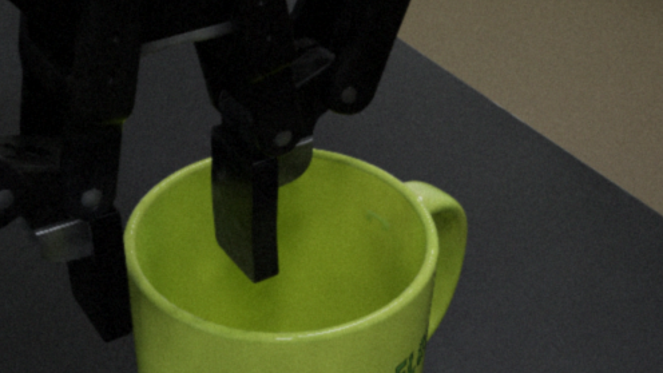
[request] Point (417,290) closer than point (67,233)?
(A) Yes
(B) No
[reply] B
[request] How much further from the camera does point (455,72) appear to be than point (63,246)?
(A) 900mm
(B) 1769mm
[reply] B
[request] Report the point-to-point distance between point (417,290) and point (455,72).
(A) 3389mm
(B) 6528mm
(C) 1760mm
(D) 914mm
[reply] C
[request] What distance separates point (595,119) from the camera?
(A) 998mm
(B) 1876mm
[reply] B
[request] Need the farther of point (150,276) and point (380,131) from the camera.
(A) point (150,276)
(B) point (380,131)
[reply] B
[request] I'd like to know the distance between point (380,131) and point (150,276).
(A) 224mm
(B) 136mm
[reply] A
